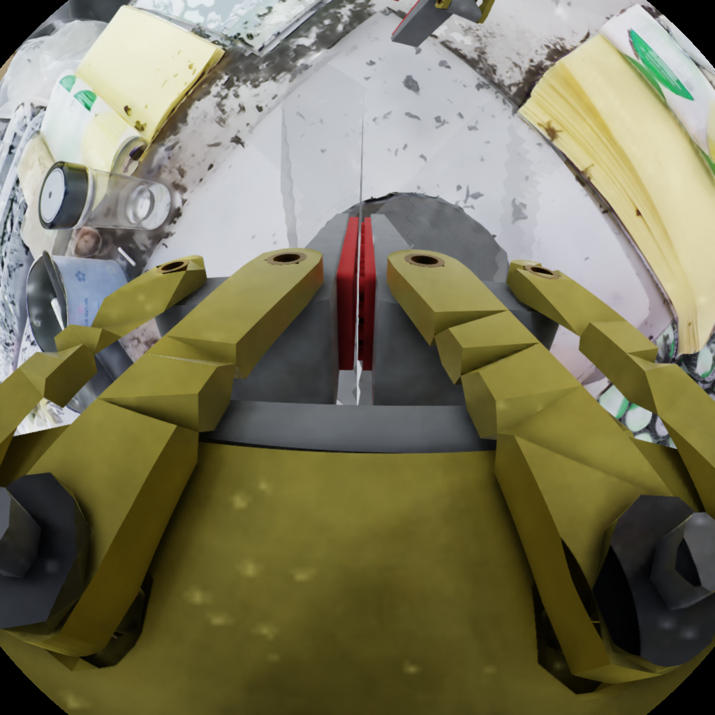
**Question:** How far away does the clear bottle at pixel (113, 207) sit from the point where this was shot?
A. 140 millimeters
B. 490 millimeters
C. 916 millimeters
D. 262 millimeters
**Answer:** D

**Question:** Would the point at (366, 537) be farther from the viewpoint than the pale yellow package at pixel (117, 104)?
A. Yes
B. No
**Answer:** B

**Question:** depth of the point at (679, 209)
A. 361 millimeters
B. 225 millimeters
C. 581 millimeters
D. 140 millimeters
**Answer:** B

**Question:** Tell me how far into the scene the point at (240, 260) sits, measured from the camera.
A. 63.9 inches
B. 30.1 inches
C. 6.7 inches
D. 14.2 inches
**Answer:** D

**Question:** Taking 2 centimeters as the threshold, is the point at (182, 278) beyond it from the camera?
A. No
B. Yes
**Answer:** B

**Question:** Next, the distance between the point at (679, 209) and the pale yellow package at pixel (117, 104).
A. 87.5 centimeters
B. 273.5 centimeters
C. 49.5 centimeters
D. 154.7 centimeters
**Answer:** A

